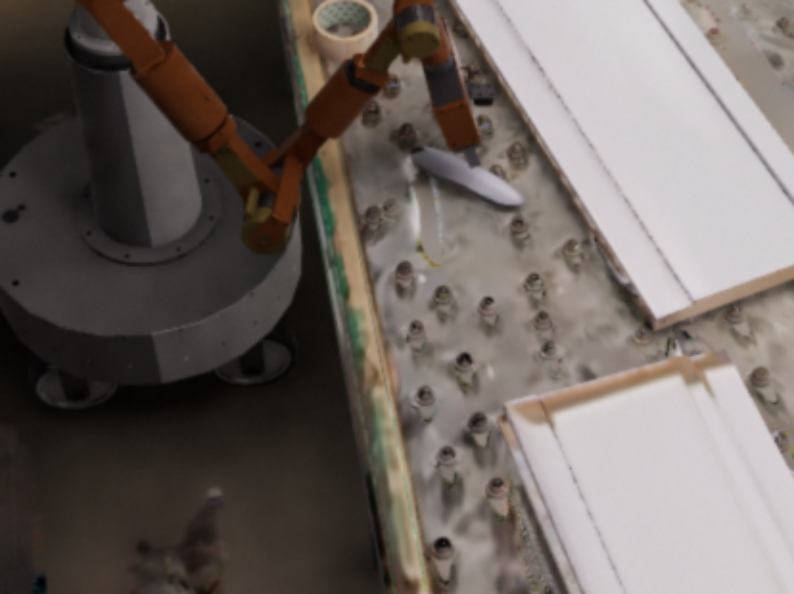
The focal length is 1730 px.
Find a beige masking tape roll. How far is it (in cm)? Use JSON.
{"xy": [342, 10], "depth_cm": 254.9}
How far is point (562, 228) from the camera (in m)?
2.328
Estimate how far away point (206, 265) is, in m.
2.951
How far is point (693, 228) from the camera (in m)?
2.263
